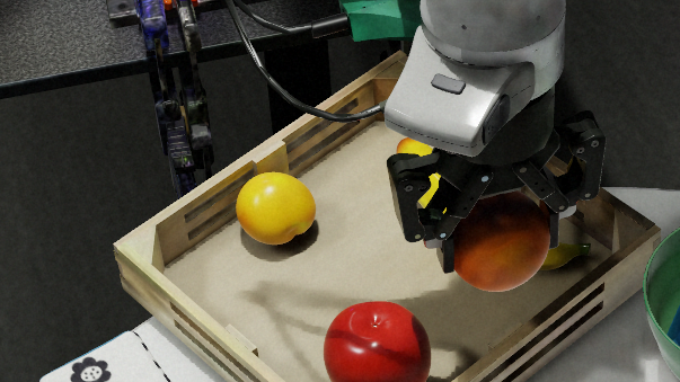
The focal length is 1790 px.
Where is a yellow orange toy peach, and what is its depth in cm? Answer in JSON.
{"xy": [257, 206], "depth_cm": 137.7}
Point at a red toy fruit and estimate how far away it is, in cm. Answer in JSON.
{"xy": [380, 340], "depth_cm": 124.3}
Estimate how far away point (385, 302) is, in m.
1.274
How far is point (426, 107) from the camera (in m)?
1.058
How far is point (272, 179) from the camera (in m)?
1.384
